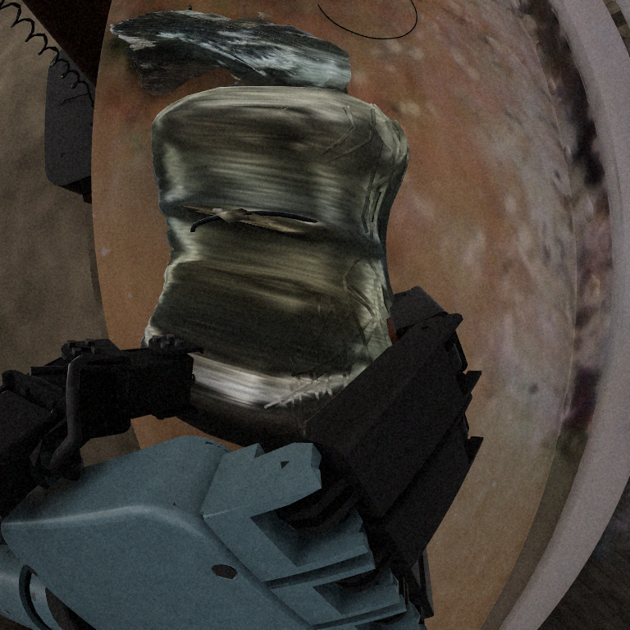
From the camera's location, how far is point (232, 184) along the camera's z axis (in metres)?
0.123

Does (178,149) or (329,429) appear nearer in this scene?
(329,429)

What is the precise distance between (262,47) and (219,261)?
123 millimetres

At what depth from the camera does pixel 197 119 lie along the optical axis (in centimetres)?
11.0

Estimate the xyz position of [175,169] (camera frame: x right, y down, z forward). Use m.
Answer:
(-0.064, -0.067, 0.130)

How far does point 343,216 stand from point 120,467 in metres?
0.108

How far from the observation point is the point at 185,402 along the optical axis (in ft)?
0.429

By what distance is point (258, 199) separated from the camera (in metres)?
0.122

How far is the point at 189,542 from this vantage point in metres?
0.046

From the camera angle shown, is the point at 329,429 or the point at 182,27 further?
the point at 182,27

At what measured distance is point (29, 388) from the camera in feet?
0.230

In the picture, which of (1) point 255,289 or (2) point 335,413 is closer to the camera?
(2) point 335,413

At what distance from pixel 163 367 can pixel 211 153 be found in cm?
8.9

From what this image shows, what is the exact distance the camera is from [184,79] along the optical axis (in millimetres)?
174

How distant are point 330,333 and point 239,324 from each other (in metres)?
0.037

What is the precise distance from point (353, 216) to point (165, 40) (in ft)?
0.568

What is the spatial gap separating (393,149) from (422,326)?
0.064 metres

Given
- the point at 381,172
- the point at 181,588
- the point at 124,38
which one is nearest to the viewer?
the point at 181,588

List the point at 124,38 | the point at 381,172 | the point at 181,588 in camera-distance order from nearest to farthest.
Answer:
1. the point at 181,588
2. the point at 381,172
3. the point at 124,38

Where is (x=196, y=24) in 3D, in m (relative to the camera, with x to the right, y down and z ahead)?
(-0.075, -0.184, 0.137)

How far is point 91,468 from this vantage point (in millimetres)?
71

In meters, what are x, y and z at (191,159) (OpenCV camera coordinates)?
(-0.054, -0.068, 0.123)

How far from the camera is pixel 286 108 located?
0.321 ft
